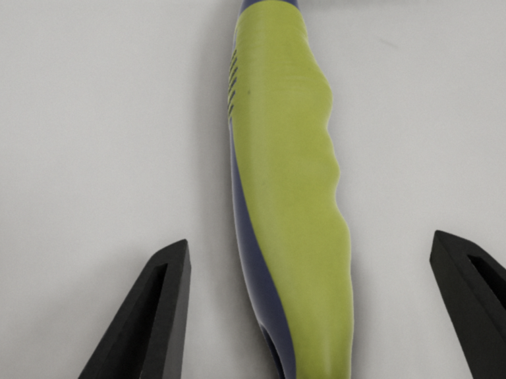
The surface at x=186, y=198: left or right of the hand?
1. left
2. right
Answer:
1
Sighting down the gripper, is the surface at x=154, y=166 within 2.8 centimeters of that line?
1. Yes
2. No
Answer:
2
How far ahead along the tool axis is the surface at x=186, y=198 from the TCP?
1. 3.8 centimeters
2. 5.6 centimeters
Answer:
1
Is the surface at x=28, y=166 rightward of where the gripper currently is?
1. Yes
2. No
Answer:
2
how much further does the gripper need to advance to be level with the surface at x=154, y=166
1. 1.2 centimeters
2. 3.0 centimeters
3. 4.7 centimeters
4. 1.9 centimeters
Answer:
3
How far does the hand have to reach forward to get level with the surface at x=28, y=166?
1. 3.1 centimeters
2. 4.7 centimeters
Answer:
2
